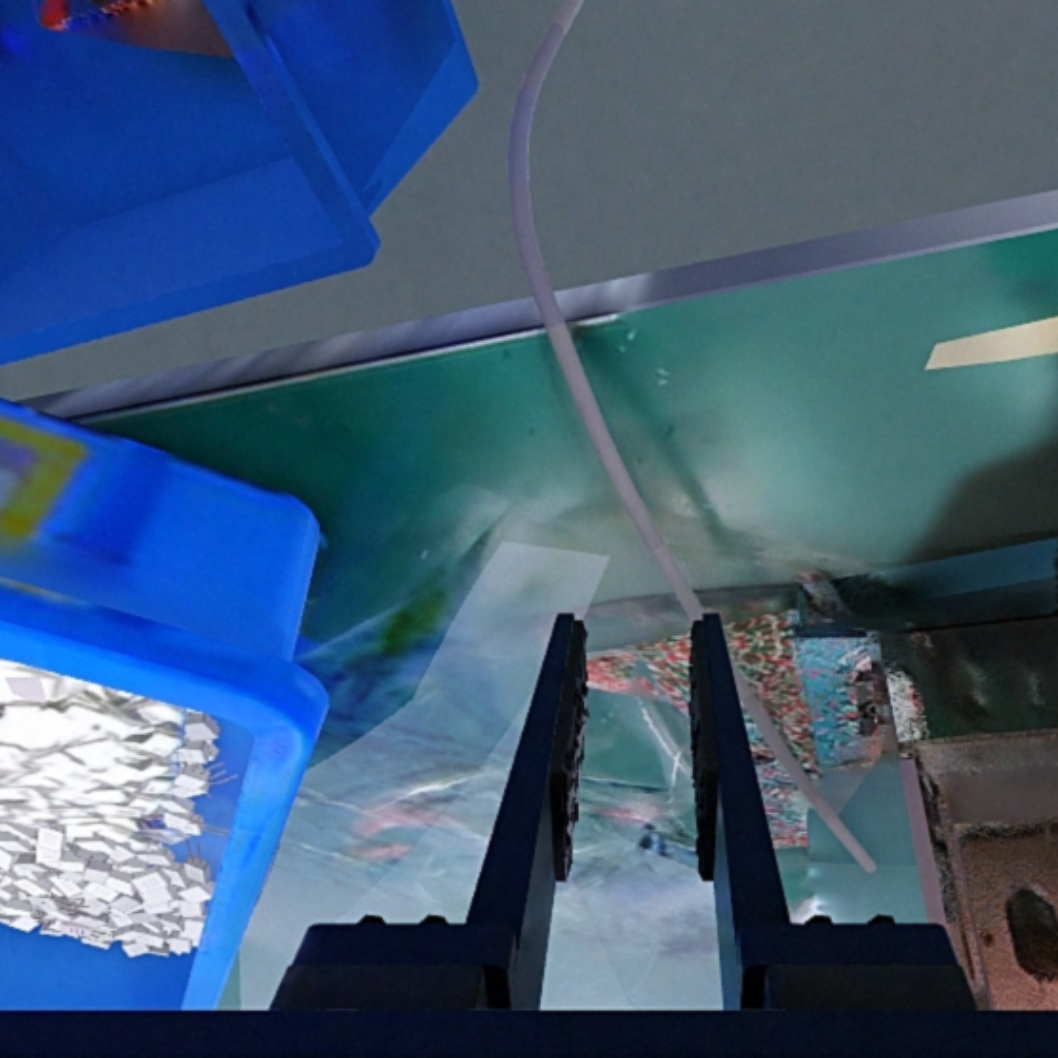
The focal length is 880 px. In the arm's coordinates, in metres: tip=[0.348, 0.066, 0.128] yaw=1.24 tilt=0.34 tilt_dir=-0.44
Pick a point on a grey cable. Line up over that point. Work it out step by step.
Grey cable: at (541, 54)
Where the gripper would land: (652, 452)
Gap right in the picture ≈ -0.033 m
Gap up in the picture ≈ 0.085 m
Picture right, in the arm's axes = (cos(yaw), sin(yaw)) = (cos(1.24), sin(1.24)) = (0.325, 0.946)
Picture up, in the arm's axes = (-sin(yaw), cos(yaw)) = (-0.946, 0.325)
Move = gap right · picture right + gap up · picture up = -0.033 · (0.325, 0.946) + 0.085 · (-0.946, 0.325) = (-0.091, -0.004) m
New position = tip + move = (0.348, 0.066) + (-0.091, -0.004) = (0.257, 0.062) m
Distance to move = √((-0.091)² + (-0.004)²) = 0.091 m
Lined up to begin with (within 0.02 m)? 0.091 ≥ 0.02, so no
